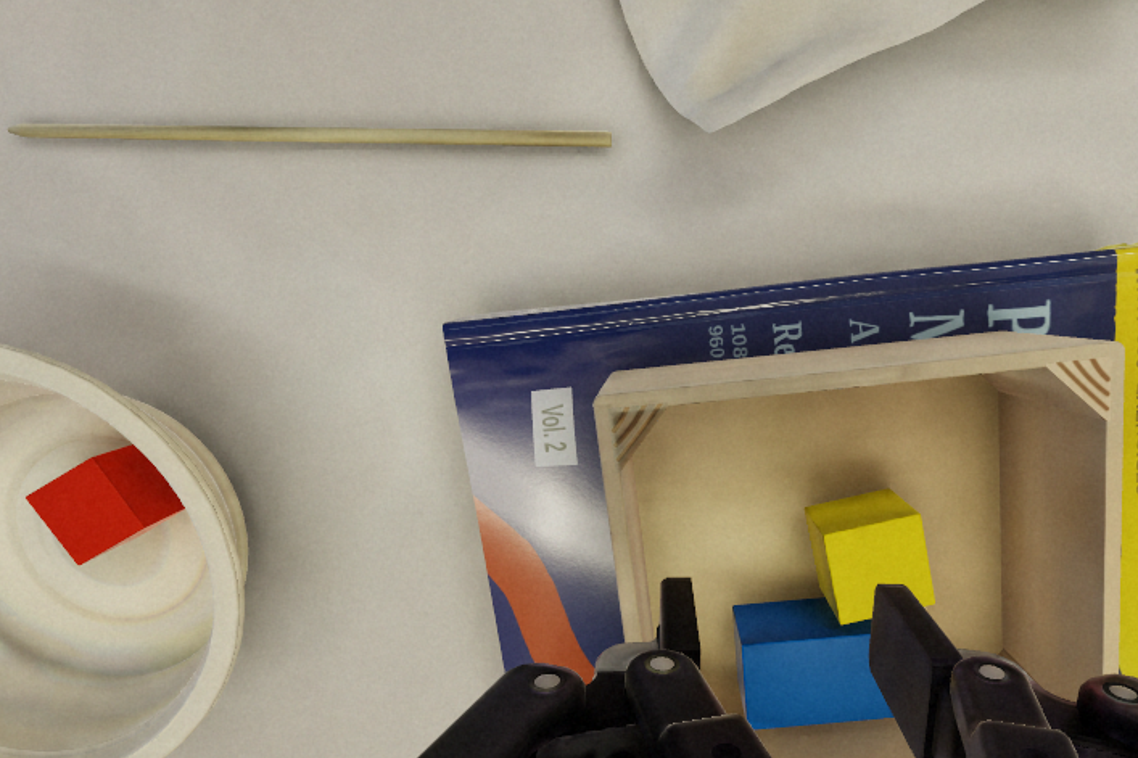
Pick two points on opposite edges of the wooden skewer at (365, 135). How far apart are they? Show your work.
True span: about 21.0 cm
Edge pixels: (8, 131), (611, 139)
Span in the image = sqrt((611 - 8)^2 + (139 - 131)^2) = 603 px
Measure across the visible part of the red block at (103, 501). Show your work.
True span: about 3.2 cm
Edge pixels: (81, 463), (128, 542)
Span in the image = sqrt((128 - 81)^2 + (542 - 463)^2) = 92 px
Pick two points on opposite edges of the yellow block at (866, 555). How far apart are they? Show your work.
True span: about 3.7 cm
Edge pixels: (816, 567), (925, 543)
Span in the image = sqrt((925 - 816)^2 + (567 - 543)^2) = 112 px
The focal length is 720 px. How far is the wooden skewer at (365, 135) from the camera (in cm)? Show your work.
Depth = focal length * true span / span in the image = 720 * 21.0 / 603 = 25.1 cm
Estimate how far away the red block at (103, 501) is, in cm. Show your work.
Depth = focal length * true span / span in the image = 720 * 3.2 / 92 = 25.0 cm
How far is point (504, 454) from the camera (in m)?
0.242
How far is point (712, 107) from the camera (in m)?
0.239
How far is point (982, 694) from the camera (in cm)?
11.4
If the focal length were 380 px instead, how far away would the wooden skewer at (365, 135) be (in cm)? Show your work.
Depth = focal length * true span / span in the image = 380 * 21.0 / 603 = 13.2 cm
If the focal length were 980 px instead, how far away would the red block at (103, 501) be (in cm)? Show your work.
Depth = focal length * true span / span in the image = 980 * 3.2 / 92 = 34.1 cm
